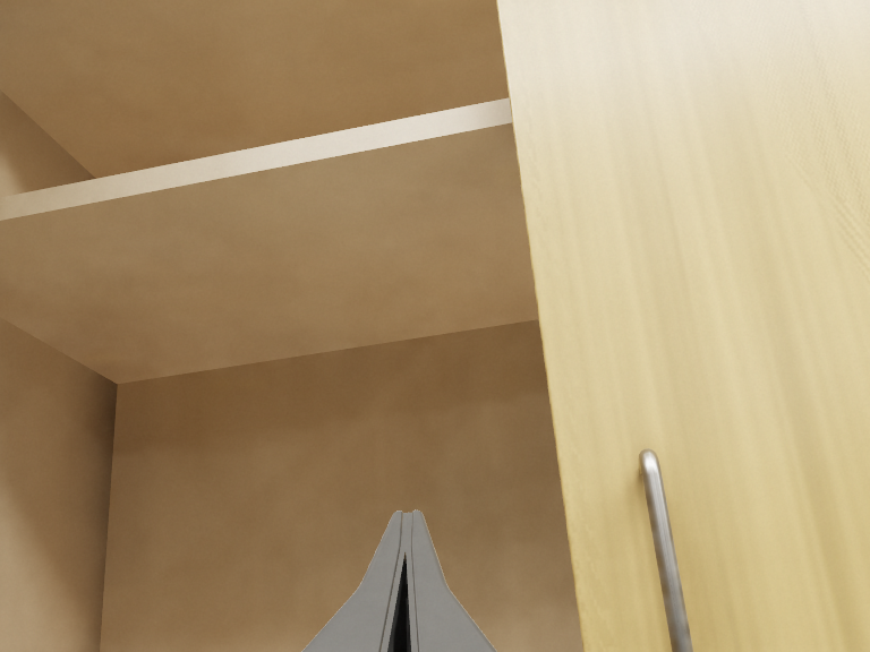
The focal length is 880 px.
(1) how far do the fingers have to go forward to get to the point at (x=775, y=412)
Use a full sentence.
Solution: The axial distance from the jaws to the point at (x=775, y=412) is 20.7 cm.
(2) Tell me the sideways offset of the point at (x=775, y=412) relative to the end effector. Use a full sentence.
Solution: Centering the tool tip on the point at (x=775, y=412) calls for a sideways translation of 15.7 cm to the right.
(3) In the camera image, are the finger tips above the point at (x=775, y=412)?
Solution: No.
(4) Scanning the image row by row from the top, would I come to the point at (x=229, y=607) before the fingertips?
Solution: No.
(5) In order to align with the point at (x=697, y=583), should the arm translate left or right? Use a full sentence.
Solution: Relative to the end effector, the point at (x=697, y=583) falls on the right.
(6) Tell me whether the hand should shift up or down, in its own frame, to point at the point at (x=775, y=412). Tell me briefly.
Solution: Move down.
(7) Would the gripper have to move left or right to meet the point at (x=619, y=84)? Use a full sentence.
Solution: The side of the gripper that the point at (x=619, y=84) is on is the right.
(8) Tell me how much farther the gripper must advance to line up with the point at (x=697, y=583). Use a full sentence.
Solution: For the fingertips to be even with the point at (x=697, y=583), the arm must advance 16.9 cm.
